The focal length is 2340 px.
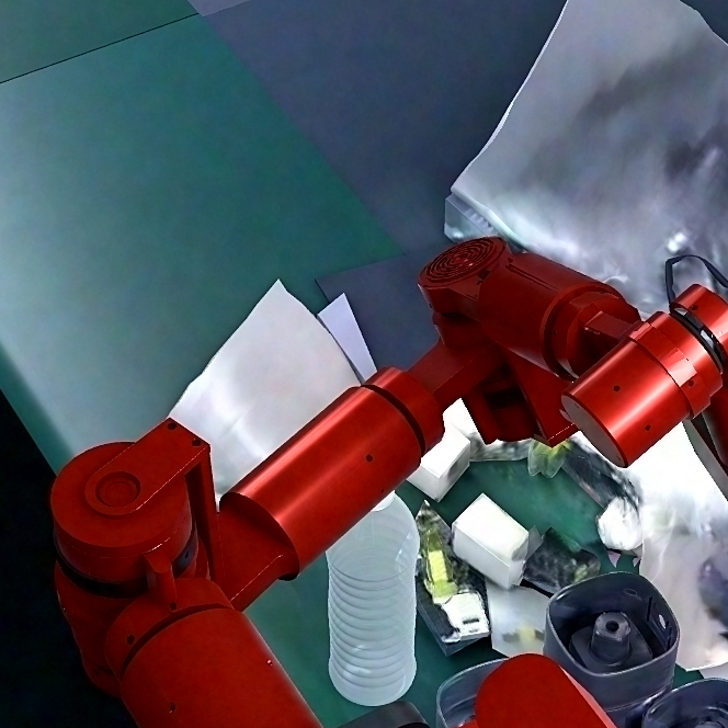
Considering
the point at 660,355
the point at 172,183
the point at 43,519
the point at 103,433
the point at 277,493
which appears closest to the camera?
the point at 660,355

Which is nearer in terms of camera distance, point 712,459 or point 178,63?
point 712,459

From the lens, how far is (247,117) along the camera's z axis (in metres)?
2.216

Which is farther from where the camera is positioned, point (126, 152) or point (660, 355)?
point (126, 152)

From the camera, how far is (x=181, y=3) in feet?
7.667

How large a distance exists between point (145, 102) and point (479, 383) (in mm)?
825

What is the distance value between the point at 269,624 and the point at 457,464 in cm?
20.9

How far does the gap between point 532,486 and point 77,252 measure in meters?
0.480

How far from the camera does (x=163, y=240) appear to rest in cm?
210.0

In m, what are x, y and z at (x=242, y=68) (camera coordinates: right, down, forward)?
(-0.117, -0.286, 2.266)

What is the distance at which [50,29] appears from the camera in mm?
2310

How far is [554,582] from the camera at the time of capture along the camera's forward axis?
5.961 ft

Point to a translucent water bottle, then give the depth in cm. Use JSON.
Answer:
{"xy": [365, 650], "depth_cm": 169.3}

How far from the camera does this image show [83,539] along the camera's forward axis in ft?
4.058

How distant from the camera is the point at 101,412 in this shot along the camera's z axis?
195.6cm

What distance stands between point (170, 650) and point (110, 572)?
0.182 feet

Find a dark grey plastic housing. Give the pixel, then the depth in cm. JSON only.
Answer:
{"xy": [715, 723], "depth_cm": 161.8}

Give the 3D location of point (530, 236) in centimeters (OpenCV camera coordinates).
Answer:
(14.3, -11.0, 201.3)

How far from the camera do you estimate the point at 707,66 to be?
216.9 centimetres
